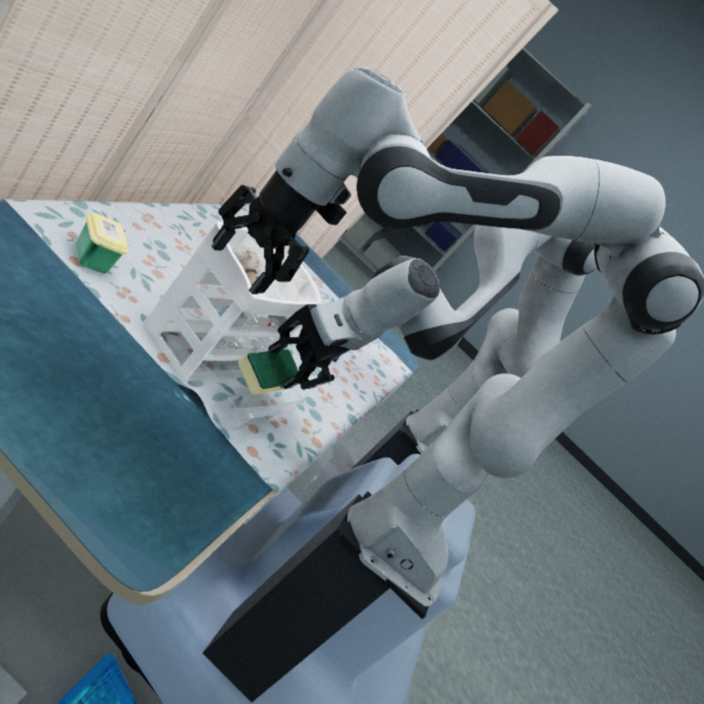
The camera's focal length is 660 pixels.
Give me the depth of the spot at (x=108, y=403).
roughly 102 centimetres
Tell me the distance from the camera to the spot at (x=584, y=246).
roughly 126 centimetres
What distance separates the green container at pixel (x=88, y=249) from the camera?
roughly 121 centimetres
